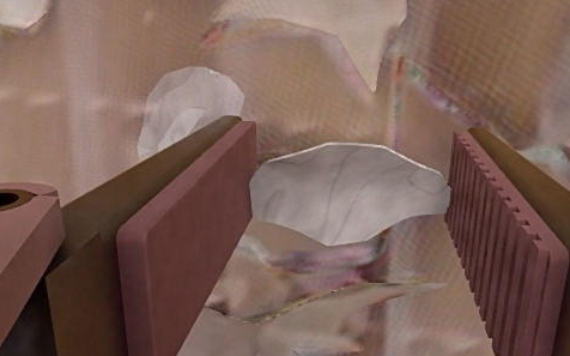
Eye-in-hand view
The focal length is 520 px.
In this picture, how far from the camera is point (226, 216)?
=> 9 cm
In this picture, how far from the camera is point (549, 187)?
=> 7 cm
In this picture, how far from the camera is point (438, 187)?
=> 10 cm
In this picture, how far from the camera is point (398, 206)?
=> 11 cm
